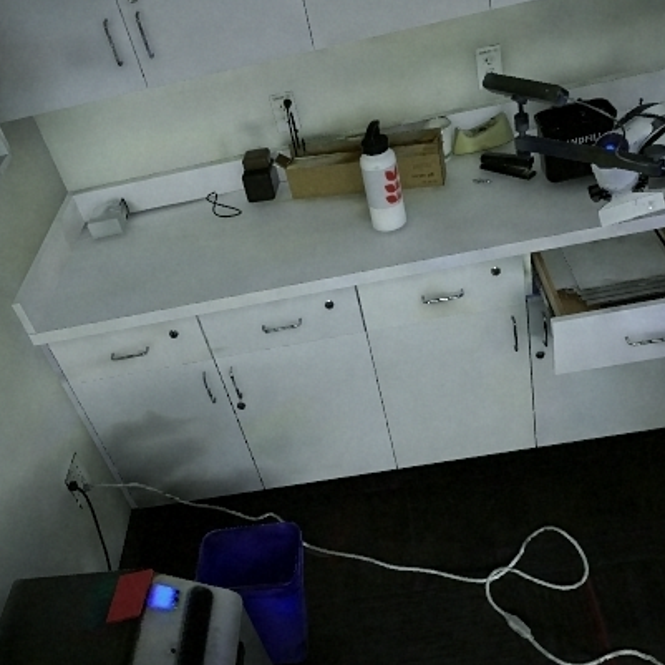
Let me know the depth of the small dark block at 261,161. Give it in centimetres. No need to be exact. Number only.
237
If I'm looking through this camera, how far away is the cupboard door at 307,405, in centimetres? No need to be exact. Number only.
231
Depth to the point at 111,664, please. Give it in centimetres. No need to be exact. Number only.
150
What's the spatial distance between the point at 380,156 and the small dark block at 261,161, in centimetres? No need to be exact. Number only.
50
Estimate how far the brown cardboard box at 337,173 lies from the cupboard door at 307,405 in the physical scene. Give it in centimetres. No need to be exact. Number only.
68
